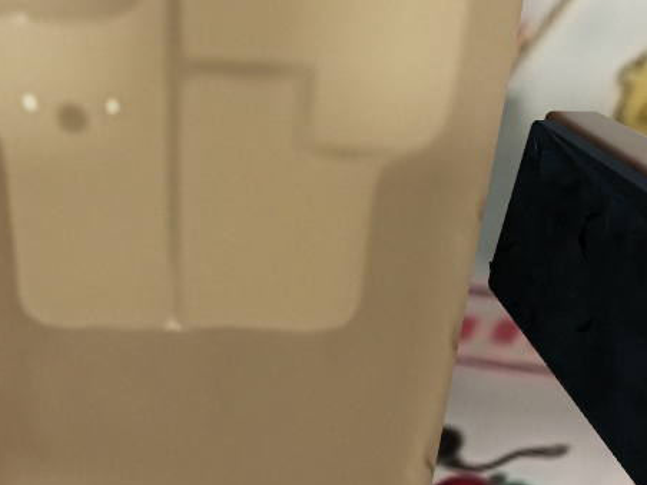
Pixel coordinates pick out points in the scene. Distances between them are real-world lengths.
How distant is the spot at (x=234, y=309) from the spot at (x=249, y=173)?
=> 2.1 centimetres
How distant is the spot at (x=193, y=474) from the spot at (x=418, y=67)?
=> 7.2 centimetres
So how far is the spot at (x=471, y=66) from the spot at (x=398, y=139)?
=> 1.2 centimetres
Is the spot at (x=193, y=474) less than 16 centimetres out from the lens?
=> yes
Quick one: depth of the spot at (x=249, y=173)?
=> 8.4 centimetres
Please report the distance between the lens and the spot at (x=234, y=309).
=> 9.1 centimetres
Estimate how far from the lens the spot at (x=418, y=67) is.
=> 8.3 centimetres
